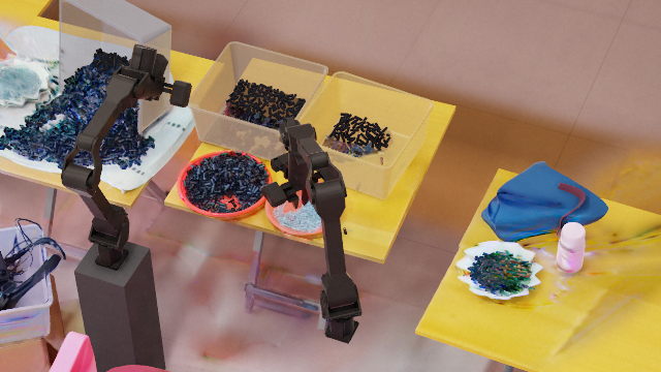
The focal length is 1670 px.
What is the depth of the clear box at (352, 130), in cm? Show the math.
Physical size ≈ 31.5 cm
Opposite edges: (303, 113), (417, 153)
Apparent size = sqrt((417 - 303)^2 + (153 - 113)^2) = 121 px
Distance from the camera = focal length * physical size / apparent size = 1670 * 31.5 / 121 = 434.8 cm
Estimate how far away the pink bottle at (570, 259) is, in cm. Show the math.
Physical size ≈ 6.3 cm
Opposite edges: (556, 258), (582, 261)
Apparent size = sqrt((582 - 556)^2 + (261 - 258)^2) = 26 px
Distance from the camera = focal length * physical size / apparent size = 1670 * 6.3 / 26 = 404.7 cm
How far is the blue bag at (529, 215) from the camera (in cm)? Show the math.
Physical size ≈ 24.2 cm
Opposite edges: (498, 236), (578, 184)
Apparent size = sqrt((578 - 498)^2 + (236 - 184)^2) = 95 px
Distance from the camera = focal length * physical size / apparent size = 1670 * 24.2 / 95 = 425.4 cm
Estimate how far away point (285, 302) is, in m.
4.623
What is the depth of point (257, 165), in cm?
436.5
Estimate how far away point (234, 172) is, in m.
4.342
